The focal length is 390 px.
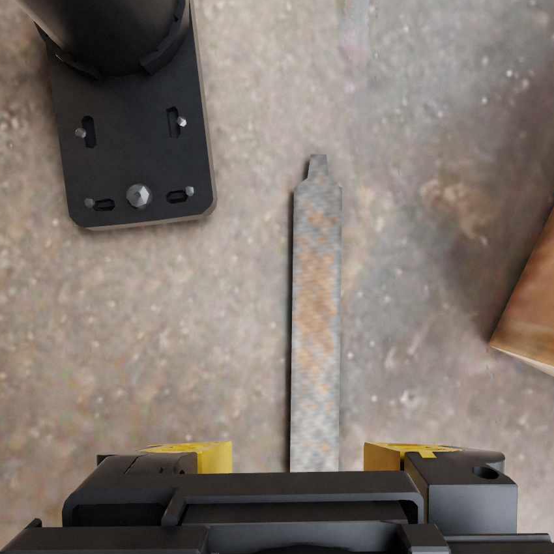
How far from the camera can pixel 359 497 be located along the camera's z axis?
0.238 ft

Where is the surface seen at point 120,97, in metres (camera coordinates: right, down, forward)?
(-0.074, -0.085, 0.190)

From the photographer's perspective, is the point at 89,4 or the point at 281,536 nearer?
the point at 281,536

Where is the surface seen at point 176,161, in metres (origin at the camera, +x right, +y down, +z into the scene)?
(-0.047, -0.054, 0.189)

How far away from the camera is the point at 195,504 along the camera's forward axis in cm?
7.3

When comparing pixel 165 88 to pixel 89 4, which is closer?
pixel 89 4

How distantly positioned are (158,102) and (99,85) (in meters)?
0.03

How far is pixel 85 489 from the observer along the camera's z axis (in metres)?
0.08

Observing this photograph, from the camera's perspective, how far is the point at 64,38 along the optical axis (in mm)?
164

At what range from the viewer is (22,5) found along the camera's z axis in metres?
0.15

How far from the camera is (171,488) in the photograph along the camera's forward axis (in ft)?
0.25

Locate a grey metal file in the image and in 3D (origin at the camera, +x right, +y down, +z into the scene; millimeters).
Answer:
[306,442], at (15, 86, 198)

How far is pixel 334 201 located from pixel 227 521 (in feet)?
0.52

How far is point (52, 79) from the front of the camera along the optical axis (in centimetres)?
19.1

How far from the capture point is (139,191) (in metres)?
0.19

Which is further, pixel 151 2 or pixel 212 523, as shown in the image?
pixel 151 2

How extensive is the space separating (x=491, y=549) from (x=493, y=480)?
0.86 inches

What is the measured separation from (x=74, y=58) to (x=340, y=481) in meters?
0.20
